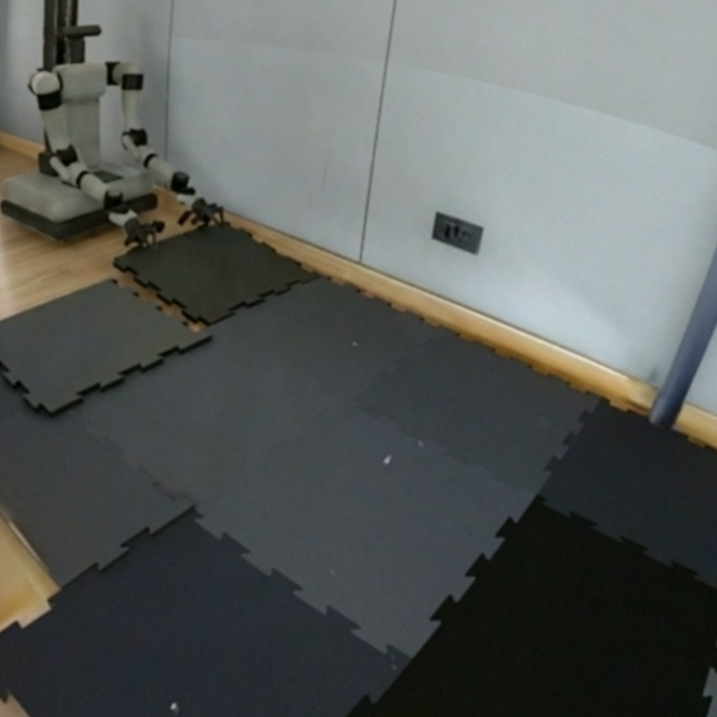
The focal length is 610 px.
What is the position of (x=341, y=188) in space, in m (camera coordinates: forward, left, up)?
(1.839, 0.056, 0.531)

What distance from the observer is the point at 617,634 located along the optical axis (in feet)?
2.925

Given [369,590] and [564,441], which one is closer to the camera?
[369,590]

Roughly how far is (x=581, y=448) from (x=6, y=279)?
5.863 feet

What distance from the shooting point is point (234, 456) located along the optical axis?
1.190 m

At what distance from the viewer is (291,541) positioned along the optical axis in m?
1.022

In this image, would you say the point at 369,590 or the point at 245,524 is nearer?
the point at 369,590

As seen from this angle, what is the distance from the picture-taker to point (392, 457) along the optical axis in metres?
1.240

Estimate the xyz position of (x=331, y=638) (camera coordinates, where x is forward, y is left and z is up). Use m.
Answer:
(0.864, 0.045, -0.429)

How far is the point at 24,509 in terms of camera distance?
985 millimetres

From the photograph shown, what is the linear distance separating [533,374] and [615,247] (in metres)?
0.404

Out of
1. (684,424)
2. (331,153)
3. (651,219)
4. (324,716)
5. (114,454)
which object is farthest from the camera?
(331,153)

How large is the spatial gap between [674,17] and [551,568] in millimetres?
1210

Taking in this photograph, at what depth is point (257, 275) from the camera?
6.082ft

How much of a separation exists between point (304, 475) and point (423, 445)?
273mm

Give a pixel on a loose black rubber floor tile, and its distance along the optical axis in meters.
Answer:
[238, 273], 1.845 meters

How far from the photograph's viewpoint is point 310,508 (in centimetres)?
109.5

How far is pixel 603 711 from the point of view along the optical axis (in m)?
0.765
